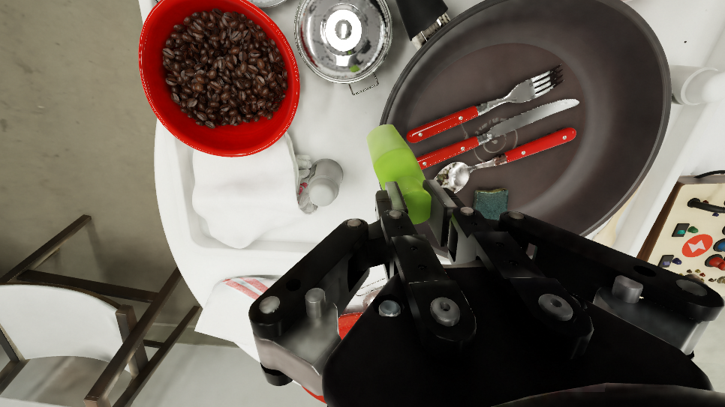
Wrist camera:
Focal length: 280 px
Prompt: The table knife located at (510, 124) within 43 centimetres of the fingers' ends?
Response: Yep

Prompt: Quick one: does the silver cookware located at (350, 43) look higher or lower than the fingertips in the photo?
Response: Higher

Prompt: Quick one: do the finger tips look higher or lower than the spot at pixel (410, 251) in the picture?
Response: Higher

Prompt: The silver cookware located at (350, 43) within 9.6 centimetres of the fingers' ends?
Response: Nope

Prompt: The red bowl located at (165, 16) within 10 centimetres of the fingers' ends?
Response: Nope

